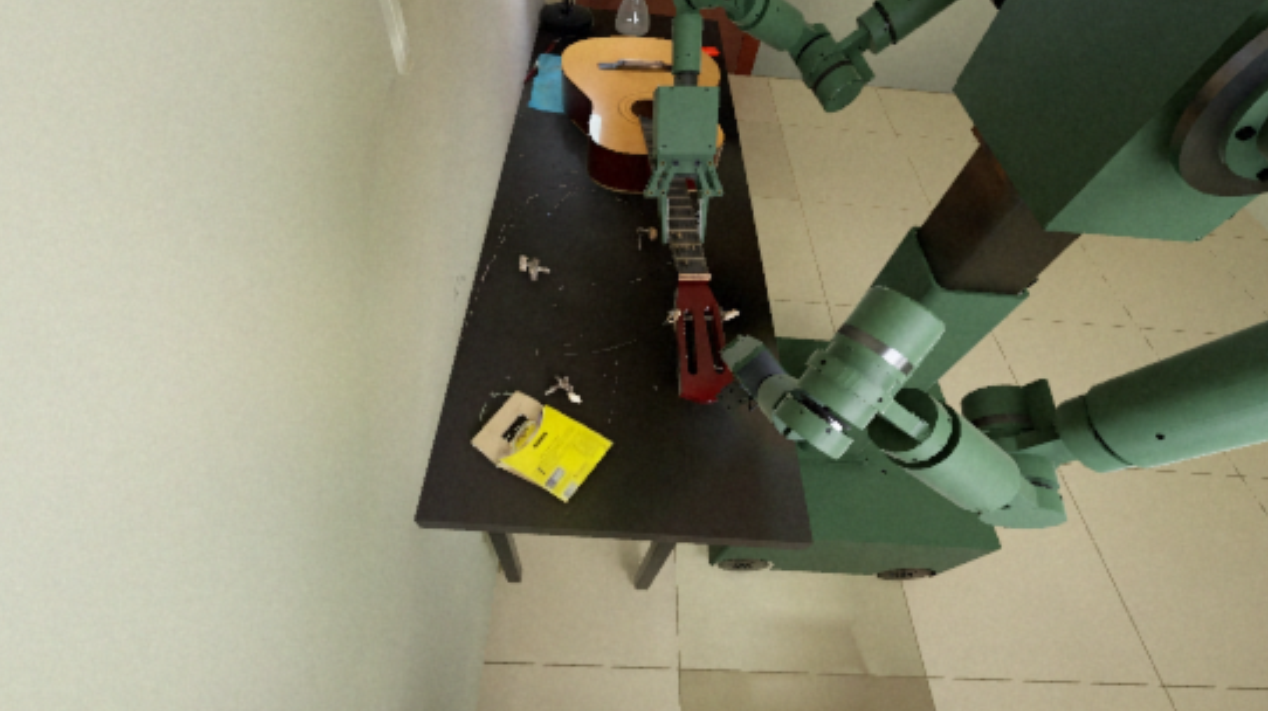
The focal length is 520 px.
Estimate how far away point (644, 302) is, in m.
0.869
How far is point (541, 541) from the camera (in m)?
1.360
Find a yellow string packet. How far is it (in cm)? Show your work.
Position in the image: (543, 445)
Endpoints: (491, 418), (589, 472)
Span in pixels = sqrt((589 - 491)**2 + (472 - 418)**2) = 112 px
Actual span ~ 15.4 cm
Distance from the camera = focal length * actual span / span in pixels = 520 * 15.4 / 112 = 71.5 cm
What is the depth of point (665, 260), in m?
0.929
